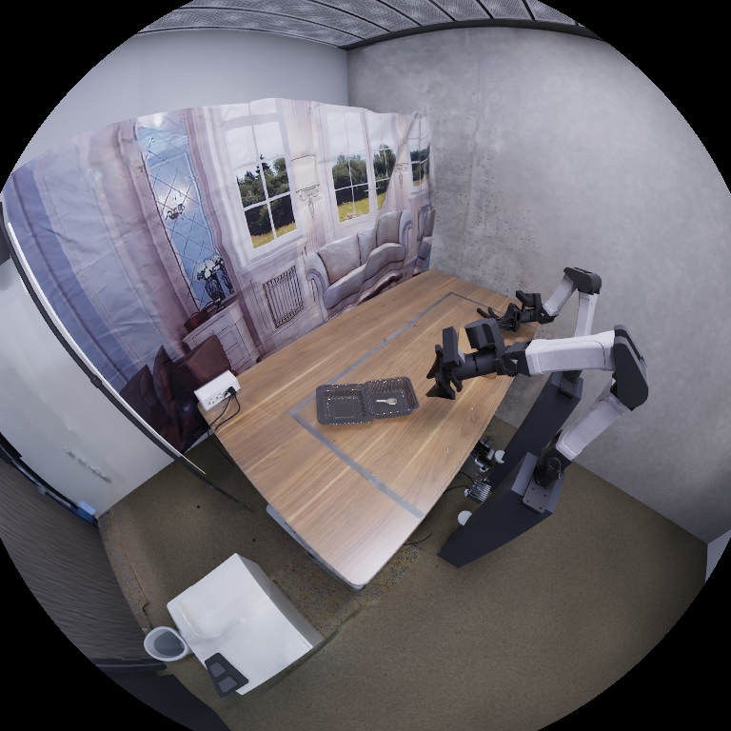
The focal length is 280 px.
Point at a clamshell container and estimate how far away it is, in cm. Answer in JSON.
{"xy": [341, 398], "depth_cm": 81.8}
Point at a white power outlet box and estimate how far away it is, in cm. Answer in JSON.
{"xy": [219, 387], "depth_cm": 78.1}
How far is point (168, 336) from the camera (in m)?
0.633
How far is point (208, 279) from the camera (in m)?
0.660
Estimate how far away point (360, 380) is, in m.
0.886
